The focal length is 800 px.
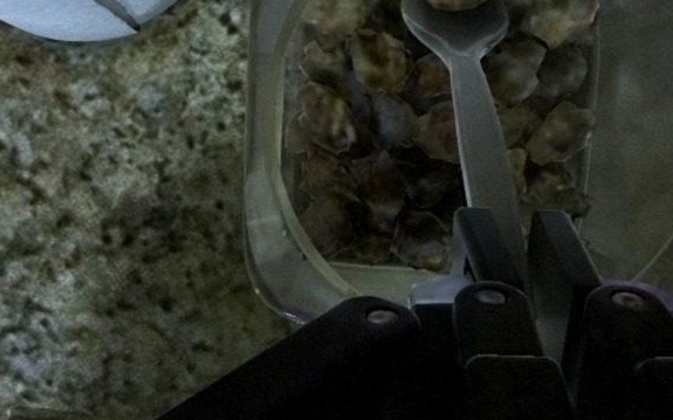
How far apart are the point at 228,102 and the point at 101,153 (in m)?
0.060

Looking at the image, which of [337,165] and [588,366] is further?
[337,165]

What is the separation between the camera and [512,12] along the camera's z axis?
11.29 inches

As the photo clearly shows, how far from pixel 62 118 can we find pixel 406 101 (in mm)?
150

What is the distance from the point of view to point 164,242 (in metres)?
0.349

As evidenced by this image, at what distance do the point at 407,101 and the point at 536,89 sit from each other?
0.048 m

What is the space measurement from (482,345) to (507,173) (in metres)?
0.087

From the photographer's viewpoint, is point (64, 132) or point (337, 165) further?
point (64, 132)

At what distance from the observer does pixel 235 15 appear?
34.0 centimetres

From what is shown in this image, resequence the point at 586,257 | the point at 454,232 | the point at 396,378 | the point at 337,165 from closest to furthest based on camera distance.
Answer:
1. the point at 396,378
2. the point at 586,257
3. the point at 454,232
4. the point at 337,165

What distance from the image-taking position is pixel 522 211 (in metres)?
0.307

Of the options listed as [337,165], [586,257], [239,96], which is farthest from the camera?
[239,96]

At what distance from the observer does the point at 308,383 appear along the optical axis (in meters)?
0.104

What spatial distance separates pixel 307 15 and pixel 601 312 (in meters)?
0.190

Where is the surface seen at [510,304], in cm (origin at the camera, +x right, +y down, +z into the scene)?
(2.6, 1.4, 12.1)

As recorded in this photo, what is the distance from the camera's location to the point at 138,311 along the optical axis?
1.155 ft

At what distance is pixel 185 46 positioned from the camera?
1.119ft

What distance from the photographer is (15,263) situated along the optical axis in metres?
0.351

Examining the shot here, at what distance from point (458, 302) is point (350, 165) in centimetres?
18.6

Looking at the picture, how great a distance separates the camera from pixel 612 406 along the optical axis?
0.414 feet

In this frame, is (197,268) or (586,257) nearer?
(586,257)

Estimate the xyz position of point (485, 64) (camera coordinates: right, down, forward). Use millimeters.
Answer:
(52, -51, 287)

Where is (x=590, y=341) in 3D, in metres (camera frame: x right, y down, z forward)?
(0.040, 0.021, 0.127)
